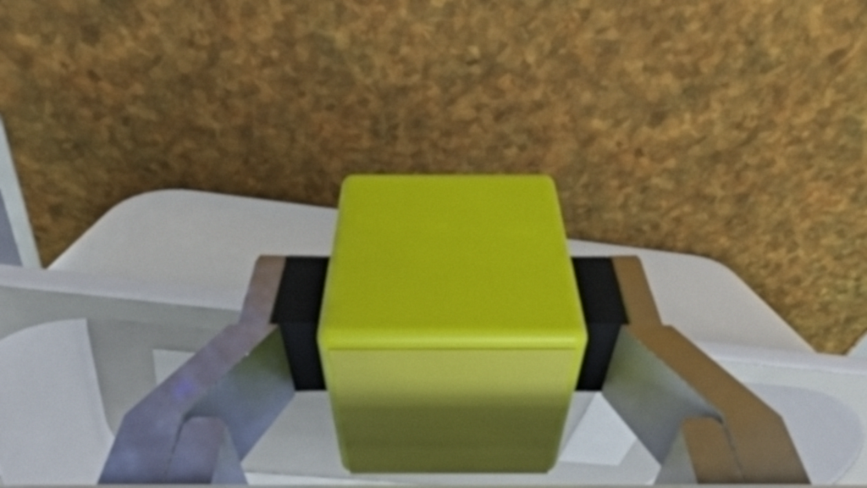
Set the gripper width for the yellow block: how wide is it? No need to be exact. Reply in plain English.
That'd be about 4 centimeters.
